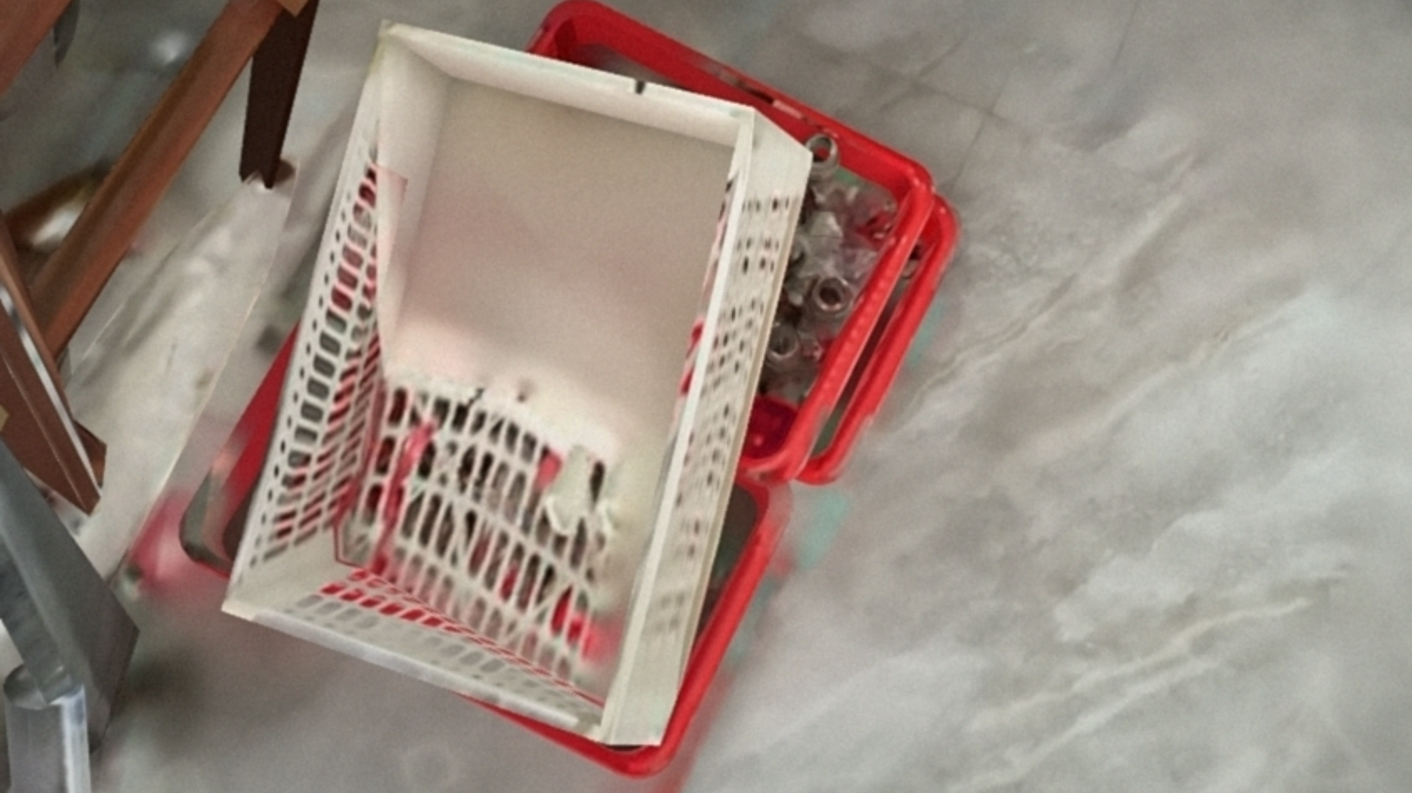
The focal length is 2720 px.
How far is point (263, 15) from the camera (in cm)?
196.4
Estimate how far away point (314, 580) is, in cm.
190.2
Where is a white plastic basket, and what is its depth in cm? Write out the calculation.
Position in the image: (594, 336)
Opposite edges: (441, 687), (608, 73)
Span in pixels = √((608 - 441)² + (687 - 73)²) = 636 px
Real span ≈ 43.1 cm
Depth = focal length × real span / span in pixels = 2720 × 43.1 / 636 = 184.3 cm
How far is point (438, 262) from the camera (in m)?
1.979
